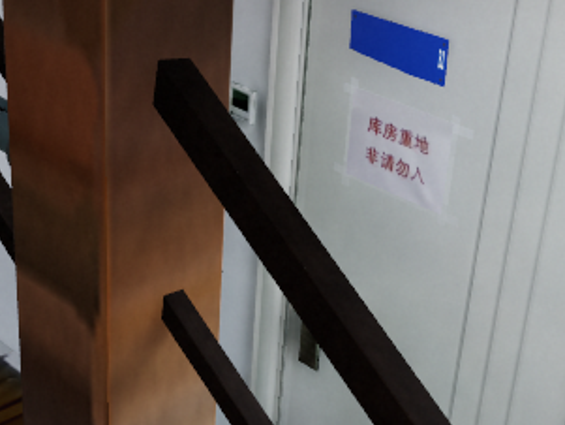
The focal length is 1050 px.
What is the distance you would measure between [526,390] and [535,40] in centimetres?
82.0

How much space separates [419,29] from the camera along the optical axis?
2.372 m

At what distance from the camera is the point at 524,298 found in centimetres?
237.0

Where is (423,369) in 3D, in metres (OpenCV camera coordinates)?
(0.357, 0.397, 2.660)

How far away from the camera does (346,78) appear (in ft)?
8.441

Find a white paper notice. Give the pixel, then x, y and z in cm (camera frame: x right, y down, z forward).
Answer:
(393, 134), at (26.6, -18.7, 251.5)

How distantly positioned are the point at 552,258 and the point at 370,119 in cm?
56.6

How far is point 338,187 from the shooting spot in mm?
2695

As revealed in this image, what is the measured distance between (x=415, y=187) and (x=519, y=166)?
0.304m

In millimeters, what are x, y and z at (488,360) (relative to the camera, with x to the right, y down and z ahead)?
(493, 352, 2498)

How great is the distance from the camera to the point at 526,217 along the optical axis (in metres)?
2.305

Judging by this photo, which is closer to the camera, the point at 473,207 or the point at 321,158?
the point at 473,207

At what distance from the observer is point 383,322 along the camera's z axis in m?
2.714

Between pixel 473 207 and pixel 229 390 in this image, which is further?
pixel 473 207

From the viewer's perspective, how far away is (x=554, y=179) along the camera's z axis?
2.227m

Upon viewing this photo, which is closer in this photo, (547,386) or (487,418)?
(547,386)

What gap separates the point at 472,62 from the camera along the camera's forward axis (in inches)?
90.37

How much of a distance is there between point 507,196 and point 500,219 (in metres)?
0.061
